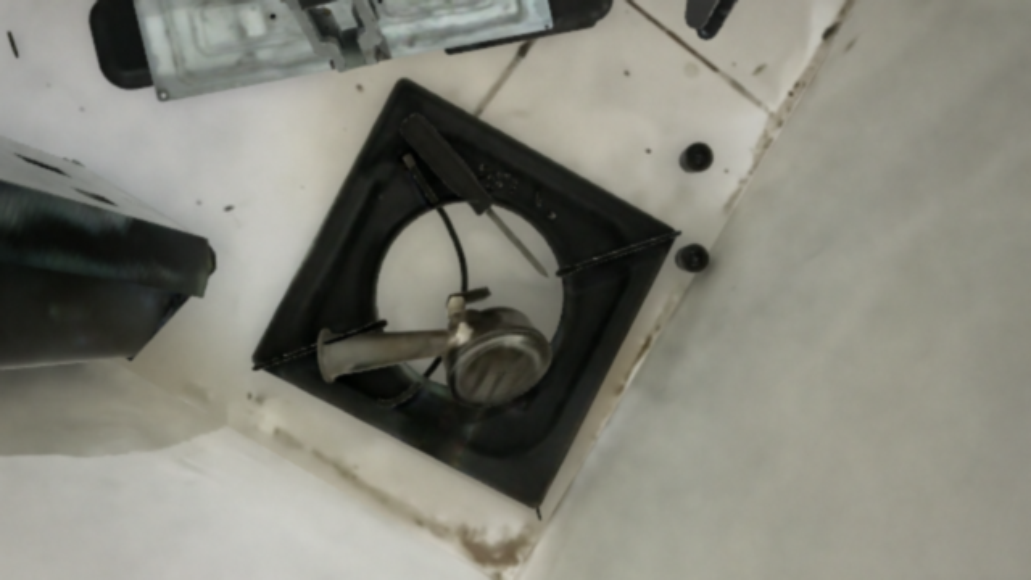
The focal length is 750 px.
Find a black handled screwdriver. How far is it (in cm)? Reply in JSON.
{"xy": [440, 161], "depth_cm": 49.5}
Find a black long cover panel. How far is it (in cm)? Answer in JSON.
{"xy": [105, 21], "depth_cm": 48.4}
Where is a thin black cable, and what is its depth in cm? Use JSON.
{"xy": [464, 271], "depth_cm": 51.2}
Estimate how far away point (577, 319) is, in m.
0.525
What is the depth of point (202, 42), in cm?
48.7
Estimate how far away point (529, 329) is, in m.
0.472
